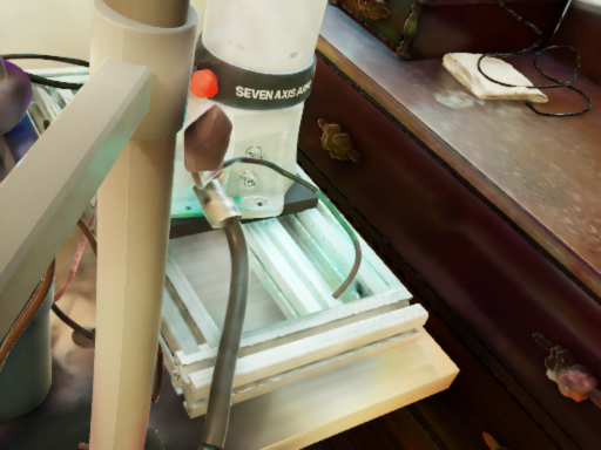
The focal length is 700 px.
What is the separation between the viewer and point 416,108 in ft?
3.340

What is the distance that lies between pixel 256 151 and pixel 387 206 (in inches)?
18.37

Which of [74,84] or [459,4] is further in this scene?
[459,4]

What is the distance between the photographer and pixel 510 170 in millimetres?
934

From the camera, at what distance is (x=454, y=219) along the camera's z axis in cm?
97.9

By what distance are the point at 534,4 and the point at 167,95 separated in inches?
43.38

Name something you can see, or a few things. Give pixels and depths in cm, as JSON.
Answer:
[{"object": "dark wooden furniture", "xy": [386, 163], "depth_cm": 108.0}, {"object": "folded cloth", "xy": [463, 62], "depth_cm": 112.1}]

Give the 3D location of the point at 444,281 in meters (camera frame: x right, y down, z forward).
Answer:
(0.211, 0.083, 1.022)

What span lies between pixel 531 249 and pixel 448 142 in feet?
0.612

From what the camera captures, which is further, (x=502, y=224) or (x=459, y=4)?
(x=459, y=4)

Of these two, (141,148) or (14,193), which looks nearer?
(14,193)

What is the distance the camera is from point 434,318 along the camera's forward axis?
1104mm

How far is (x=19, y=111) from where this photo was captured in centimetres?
46.7

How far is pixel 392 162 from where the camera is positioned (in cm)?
106.8

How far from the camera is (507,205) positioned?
877 mm

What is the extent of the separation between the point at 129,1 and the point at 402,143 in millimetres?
809

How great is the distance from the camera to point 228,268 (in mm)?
704

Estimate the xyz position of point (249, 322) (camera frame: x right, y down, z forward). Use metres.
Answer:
(-0.048, 0.092, 0.654)
